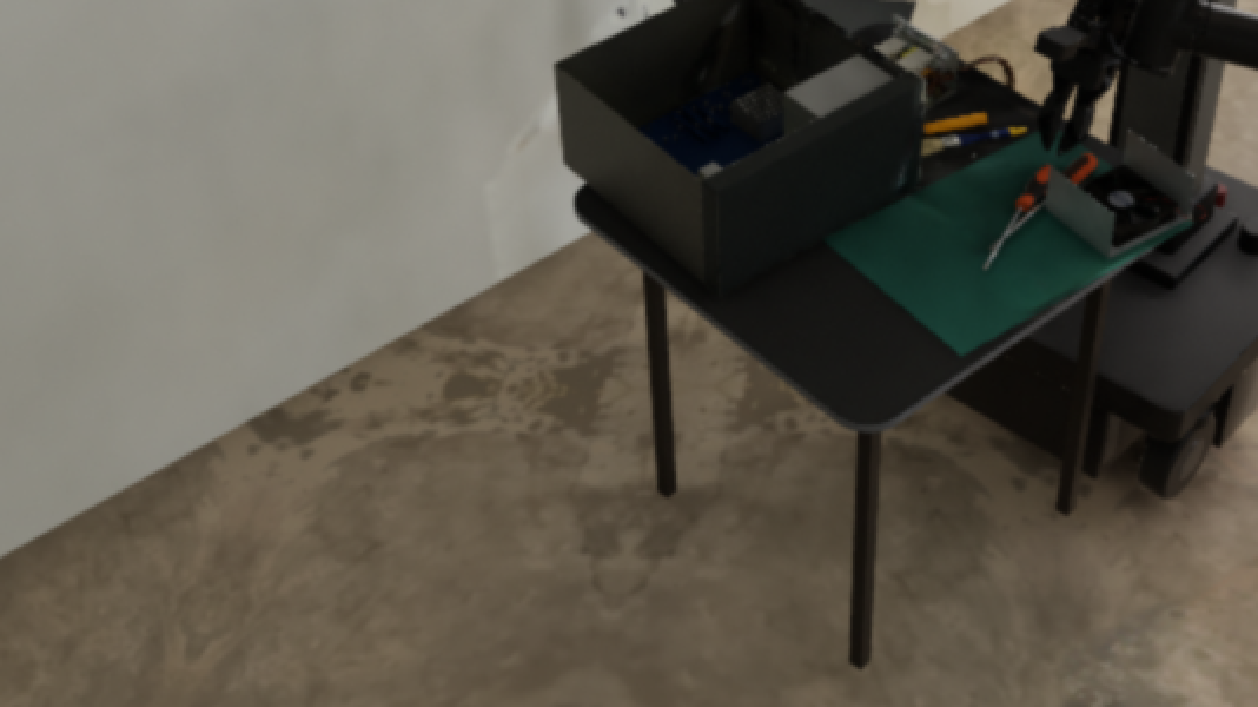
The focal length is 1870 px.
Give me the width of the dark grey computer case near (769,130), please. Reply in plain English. That'd be about 1.6 ft.
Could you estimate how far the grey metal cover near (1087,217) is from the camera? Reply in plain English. Somewhere near 9.1 ft.
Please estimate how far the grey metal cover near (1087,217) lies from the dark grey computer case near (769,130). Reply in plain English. It comes to 1.7 ft.
